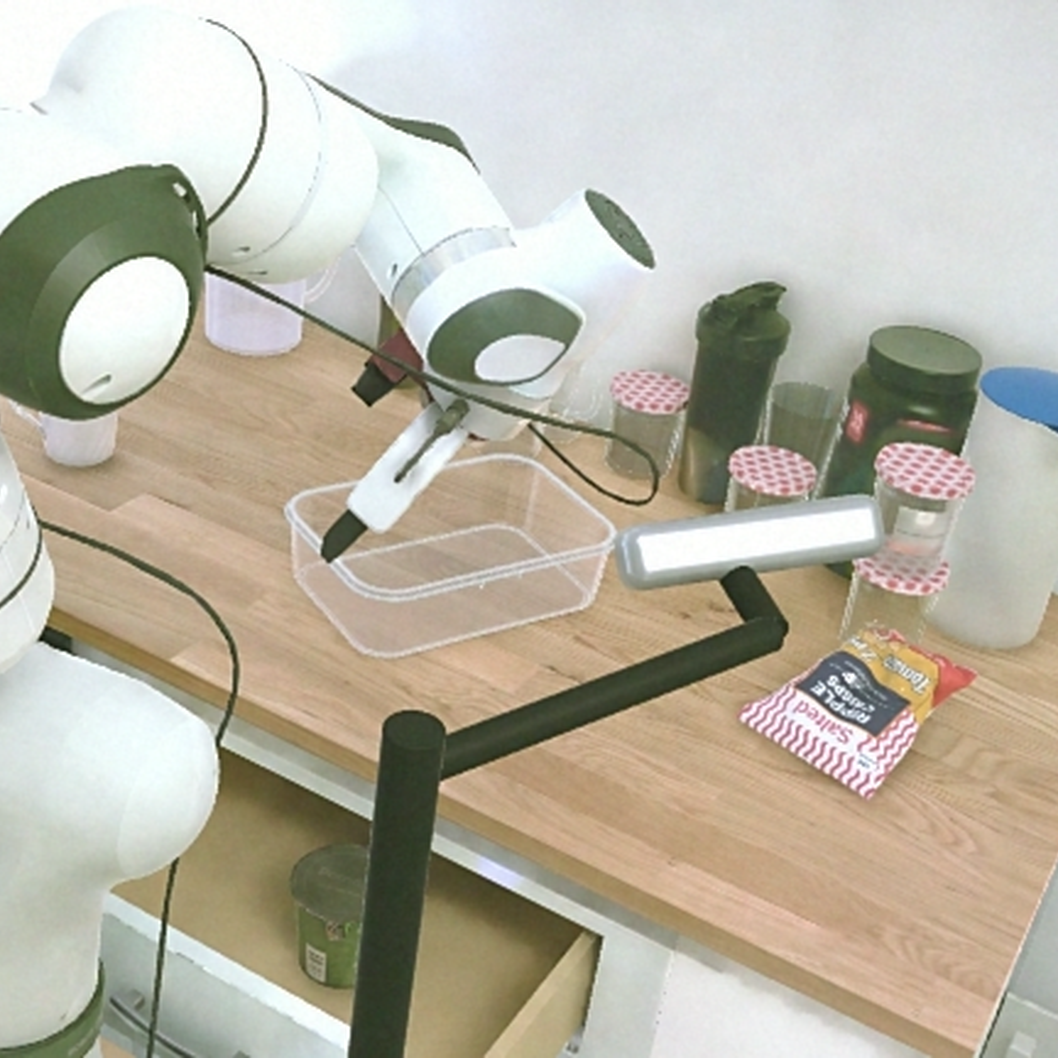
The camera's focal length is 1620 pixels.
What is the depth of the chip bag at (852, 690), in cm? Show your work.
True span ≈ 10.1 cm
Endpoints: (820, 661), (910, 742)
Span in pixels = √((910 − 820)² + (742 − 661)²) = 121 px
Distance = focal length × true span ÷ span in pixels = 1620 × 10.1 ÷ 121 = 135.2 cm
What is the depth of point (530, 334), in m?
1.018
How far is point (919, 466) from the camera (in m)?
1.416
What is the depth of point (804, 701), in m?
1.361
